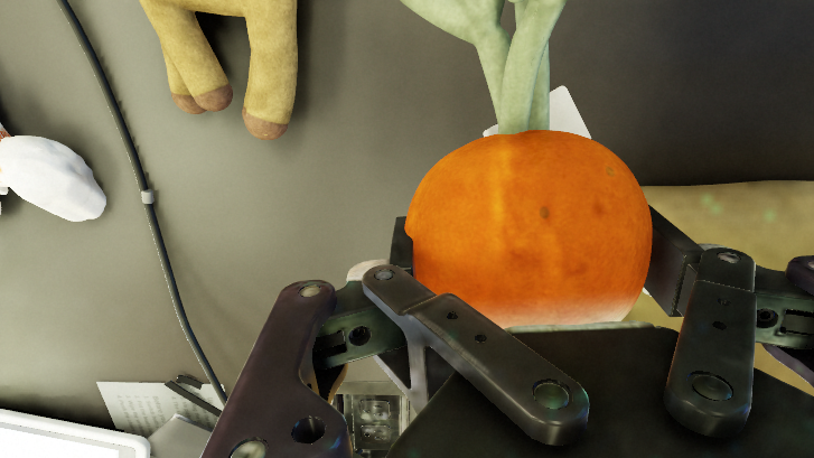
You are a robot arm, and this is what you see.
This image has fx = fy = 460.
Input: does the white plush toy near column 44, row 171 fall within 20 centimetres of gripper tips
Output: No
Input: The brown plush toy near column 183, row 34, relative to the gripper: left side or right side?
Output: Left
Input: sideways and vertical correction to aim the gripper at the black cable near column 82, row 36? A rough figure will do.
Output: Left: 28 centimetres, up: 5 centimetres
Input: How far must you still advance to be level with the brown plush toy near column 183, row 34? A rough figure will do.
Output: 18 centimetres
Input: What advance is still needed to bring the fingertips level with the black cable? A rough figure will do.
Output: 22 centimetres
Input: Say whether I should move up or down, in my camera's view, to point at the brown plush toy near column 183, row 34.
Output: Up
